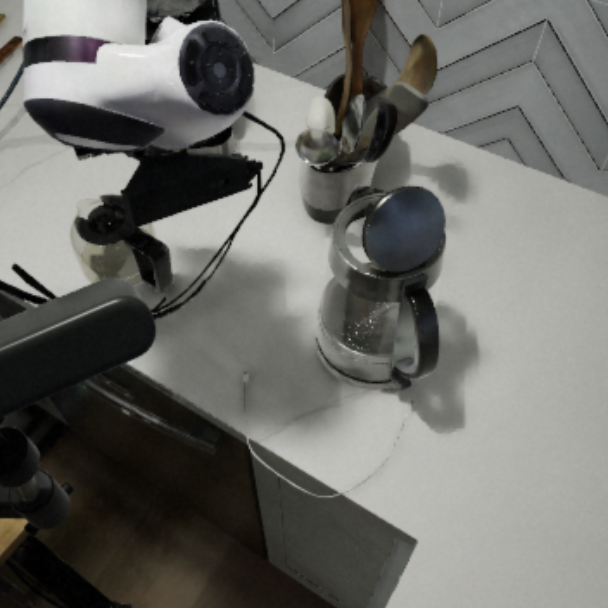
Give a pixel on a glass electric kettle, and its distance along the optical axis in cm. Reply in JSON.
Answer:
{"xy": [356, 311], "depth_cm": 81.3}

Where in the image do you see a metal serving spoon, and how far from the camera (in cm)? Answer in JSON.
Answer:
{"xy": [322, 144], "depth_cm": 89.2}

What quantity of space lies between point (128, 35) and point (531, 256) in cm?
73.1

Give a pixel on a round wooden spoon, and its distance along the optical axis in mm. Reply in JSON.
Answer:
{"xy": [422, 66], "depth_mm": 905}

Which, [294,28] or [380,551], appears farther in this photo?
[294,28]

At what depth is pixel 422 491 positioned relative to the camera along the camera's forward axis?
868mm

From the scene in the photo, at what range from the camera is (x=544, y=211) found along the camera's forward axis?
1.115 metres

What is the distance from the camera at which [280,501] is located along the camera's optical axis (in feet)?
3.702

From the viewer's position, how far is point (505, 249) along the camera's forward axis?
1.074m

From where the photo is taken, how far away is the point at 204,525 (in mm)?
1741

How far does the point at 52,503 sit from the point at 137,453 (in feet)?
3.842

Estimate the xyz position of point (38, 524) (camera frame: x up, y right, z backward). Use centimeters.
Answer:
(-12.2, -14.6, -37.1)

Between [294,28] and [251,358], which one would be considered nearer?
[251,358]

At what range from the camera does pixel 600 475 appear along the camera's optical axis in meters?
0.881

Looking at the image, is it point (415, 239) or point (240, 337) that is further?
point (240, 337)

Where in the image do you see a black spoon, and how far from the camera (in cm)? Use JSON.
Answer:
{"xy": [391, 121], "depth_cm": 77.8}

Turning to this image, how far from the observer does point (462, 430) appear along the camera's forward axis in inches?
35.91

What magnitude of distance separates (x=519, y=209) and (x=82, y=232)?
0.670 m

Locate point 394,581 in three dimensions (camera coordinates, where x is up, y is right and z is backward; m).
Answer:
(-0.466, 0.151, -1.175)

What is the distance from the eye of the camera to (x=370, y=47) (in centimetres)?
115.4

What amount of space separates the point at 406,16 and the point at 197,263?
1.620 ft
